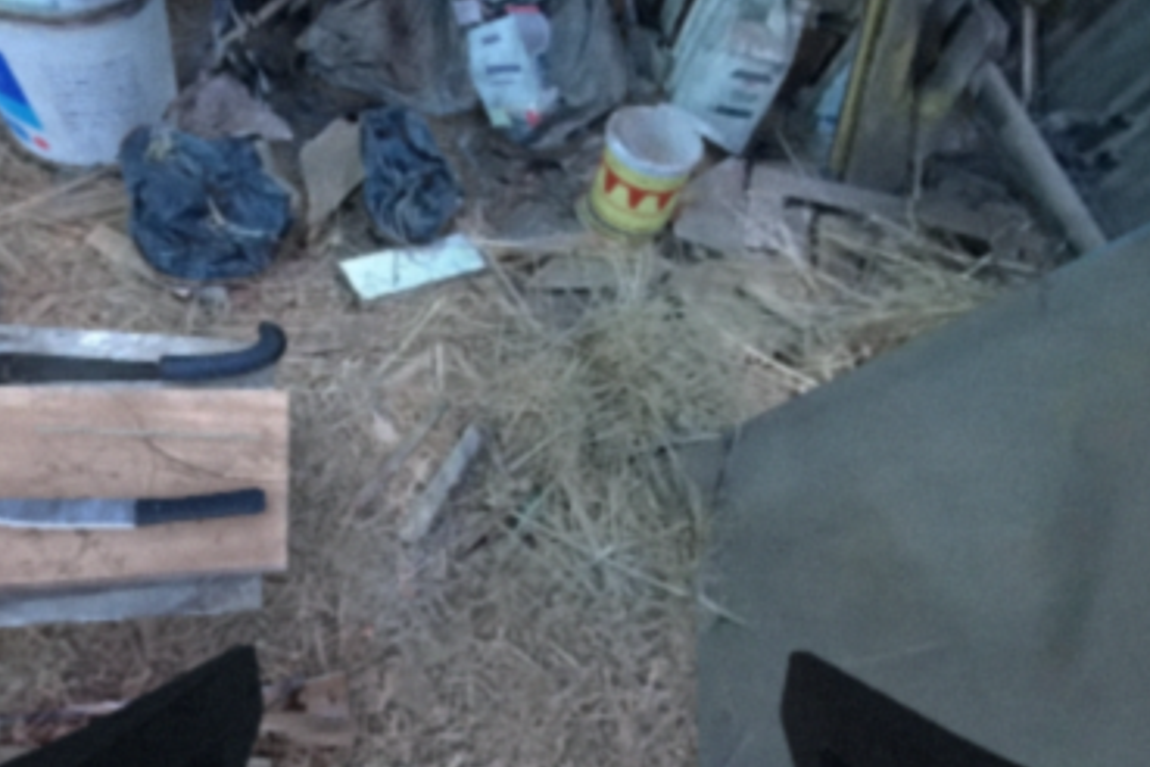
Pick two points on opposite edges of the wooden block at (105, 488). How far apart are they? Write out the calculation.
Actual span ~ 19.7 cm
Endpoints: (105, 387), (105, 582)
Span in pixels = 582 - 387 = 195 px
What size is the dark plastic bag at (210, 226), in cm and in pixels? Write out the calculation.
Actual span ~ 19.7 cm
Endpoints: (210, 140), (210, 280)
Span in pixels = 280 - 140 = 140 px
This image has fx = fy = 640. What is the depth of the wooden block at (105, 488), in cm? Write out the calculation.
Depth = focal length * actual span / span in pixels = 640 * 19.7 / 195 = 64.7 cm
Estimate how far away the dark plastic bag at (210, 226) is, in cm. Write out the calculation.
Depth = focal length * actual span / span in pixels = 640 * 19.7 / 140 = 90.1 cm
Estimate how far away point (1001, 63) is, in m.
1.486
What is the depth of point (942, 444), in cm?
66.2
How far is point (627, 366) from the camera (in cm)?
98.2
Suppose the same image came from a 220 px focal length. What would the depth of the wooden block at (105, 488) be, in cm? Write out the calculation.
Depth = focal length * actual span / span in pixels = 220 * 19.7 / 195 = 22.2 cm
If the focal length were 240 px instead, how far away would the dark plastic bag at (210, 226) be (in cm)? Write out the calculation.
Depth = focal length * actual span / span in pixels = 240 * 19.7 / 140 = 33.8 cm
